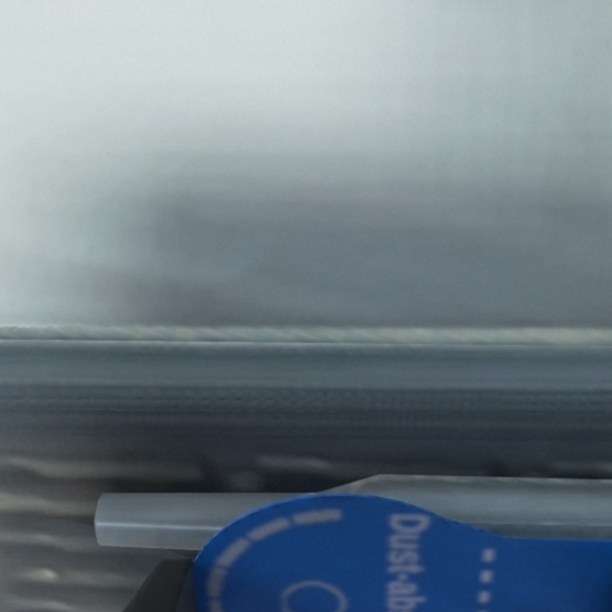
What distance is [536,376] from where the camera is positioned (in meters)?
0.15

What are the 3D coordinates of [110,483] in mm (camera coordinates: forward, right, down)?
(153, -24, 21)

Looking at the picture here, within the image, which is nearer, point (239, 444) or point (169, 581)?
point (169, 581)

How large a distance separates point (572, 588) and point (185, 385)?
0.05 meters

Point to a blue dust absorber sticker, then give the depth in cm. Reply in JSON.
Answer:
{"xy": [330, 573], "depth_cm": 11.6}

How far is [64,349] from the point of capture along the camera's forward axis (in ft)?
0.50

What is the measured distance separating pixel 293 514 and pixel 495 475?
44 millimetres

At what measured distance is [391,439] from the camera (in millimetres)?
145

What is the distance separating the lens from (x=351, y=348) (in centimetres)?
15.1

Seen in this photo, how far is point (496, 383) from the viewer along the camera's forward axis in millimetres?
145

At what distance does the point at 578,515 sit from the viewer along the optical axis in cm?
14.1

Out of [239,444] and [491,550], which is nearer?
[491,550]

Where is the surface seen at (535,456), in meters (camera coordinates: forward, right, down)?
(0.145, 0.027, 0.018)

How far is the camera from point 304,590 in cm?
11.8

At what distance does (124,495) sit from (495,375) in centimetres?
4.6

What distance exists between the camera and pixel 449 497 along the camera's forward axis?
14.3cm
